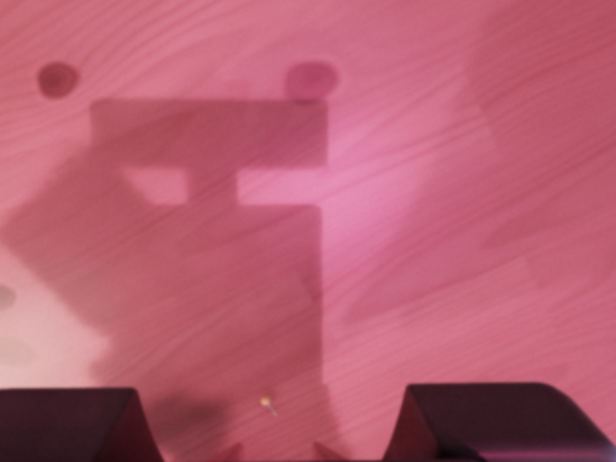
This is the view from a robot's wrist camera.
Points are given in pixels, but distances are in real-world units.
If I drew a straight line from the spot at x=484, y=229 to the spot at x=391, y=306, how long would it be? -> About 2.2 inches.
Is the spot at x=391, y=306 further away from the camera than the spot at x=188, y=67? (yes/no) -> Yes.
The spot at x=43, y=347 is how far from the spot at x=188, y=67? -> About 6.0 inches.
Give me the depth of the spot at x=426, y=155. -> About 7.2 inches.
How far does the camera sit from the spot at x=43, y=347? -> About 7.3 inches.
